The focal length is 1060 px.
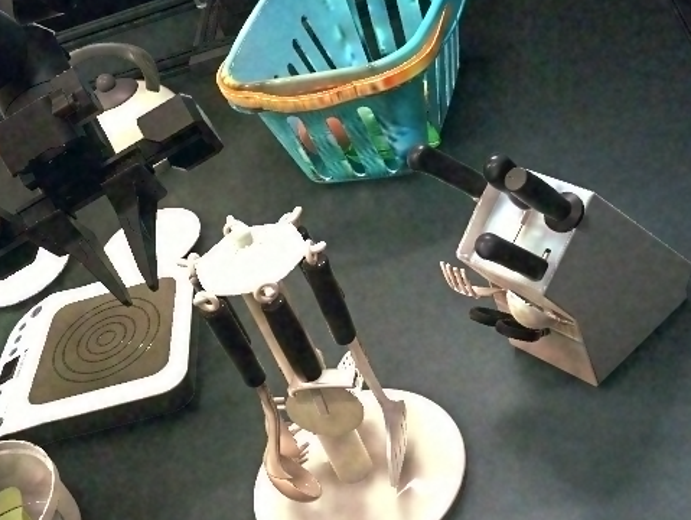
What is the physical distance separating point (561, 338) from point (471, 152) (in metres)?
0.287

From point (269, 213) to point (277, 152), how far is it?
0.309ft

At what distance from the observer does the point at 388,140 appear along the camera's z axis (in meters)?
0.870

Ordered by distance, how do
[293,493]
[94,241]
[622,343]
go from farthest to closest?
[94,241], [622,343], [293,493]

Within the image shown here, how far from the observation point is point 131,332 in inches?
31.87

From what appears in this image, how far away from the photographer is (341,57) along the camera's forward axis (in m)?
1.043

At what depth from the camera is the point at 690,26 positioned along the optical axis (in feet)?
2.978

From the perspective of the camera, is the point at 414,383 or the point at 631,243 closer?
the point at 631,243

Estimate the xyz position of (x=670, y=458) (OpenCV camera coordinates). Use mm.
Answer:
(186, 114, 613)

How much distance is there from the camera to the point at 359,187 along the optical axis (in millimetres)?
918

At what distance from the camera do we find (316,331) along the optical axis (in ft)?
2.604

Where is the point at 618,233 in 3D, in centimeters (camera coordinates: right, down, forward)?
(15.9, -1.6, 62.5)

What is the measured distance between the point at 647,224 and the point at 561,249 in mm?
194

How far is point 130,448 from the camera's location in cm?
76.2

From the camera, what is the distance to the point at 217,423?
2.470ft

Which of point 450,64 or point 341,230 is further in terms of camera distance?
point 450,64

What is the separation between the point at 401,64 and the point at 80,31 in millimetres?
680
